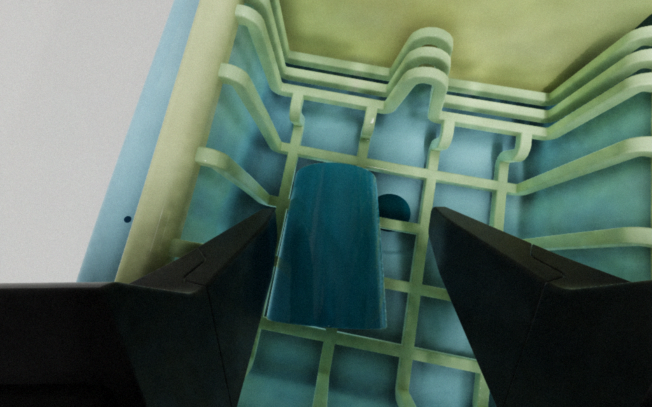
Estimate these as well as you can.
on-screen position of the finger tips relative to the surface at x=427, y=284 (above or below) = above
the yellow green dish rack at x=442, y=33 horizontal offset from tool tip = 29 millimetres right
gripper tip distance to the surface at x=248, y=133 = 64 millimetres
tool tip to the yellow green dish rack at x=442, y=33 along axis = 27 millimetres
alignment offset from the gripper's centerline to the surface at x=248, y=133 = 42 millimetres left / 19 millimetres up
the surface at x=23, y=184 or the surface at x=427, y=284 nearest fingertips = the surface at x=427, y=284
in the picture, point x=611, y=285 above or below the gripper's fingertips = below
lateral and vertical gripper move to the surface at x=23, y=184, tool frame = 183 millimetres left / 21 millimetres down
